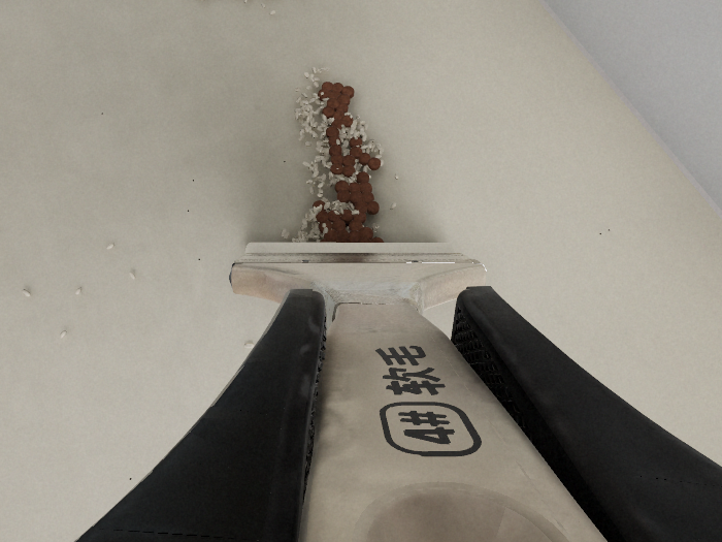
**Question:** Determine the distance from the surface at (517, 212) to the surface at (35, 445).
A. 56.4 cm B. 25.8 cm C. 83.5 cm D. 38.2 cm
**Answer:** B. 25.8 cm

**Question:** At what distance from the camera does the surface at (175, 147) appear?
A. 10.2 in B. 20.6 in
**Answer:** A. 10.2 in

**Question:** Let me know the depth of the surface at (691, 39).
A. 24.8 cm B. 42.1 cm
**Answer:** A. 24.8 cm

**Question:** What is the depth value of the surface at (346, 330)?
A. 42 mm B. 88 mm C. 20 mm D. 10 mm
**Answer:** B. 88 mm

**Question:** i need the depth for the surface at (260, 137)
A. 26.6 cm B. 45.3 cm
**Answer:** A. 26.6 cm

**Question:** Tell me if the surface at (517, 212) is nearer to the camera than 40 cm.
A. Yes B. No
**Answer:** A. Yes

